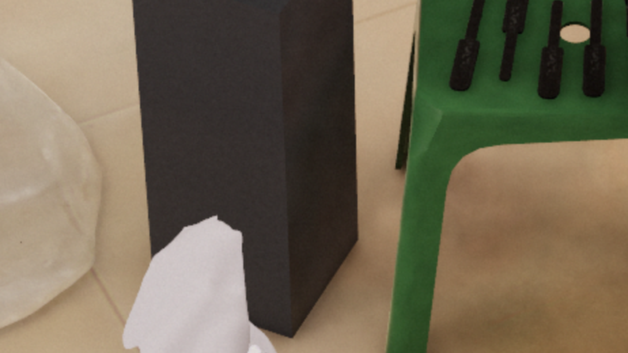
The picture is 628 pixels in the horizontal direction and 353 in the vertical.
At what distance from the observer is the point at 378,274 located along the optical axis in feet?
11.875

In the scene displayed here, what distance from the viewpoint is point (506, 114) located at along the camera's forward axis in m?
3.364

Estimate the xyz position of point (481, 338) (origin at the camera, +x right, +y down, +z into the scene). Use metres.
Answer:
(0.151, 0.146, 3.557)

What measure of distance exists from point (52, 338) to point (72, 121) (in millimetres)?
263

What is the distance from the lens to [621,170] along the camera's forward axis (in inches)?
146.15

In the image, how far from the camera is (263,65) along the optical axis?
3.343 meters

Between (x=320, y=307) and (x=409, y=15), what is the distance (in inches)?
16.09

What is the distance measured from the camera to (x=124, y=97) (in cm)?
380.3

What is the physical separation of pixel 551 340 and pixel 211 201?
1.098ft

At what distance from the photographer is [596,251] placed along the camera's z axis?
3.634m

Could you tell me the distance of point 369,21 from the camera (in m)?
3.874

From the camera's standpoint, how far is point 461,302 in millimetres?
3592

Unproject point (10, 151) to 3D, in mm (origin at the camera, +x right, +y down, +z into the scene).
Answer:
(-284, -24, 3701)

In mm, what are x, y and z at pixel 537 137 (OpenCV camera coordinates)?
(190, -33, 3376)

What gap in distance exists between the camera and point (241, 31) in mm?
3328
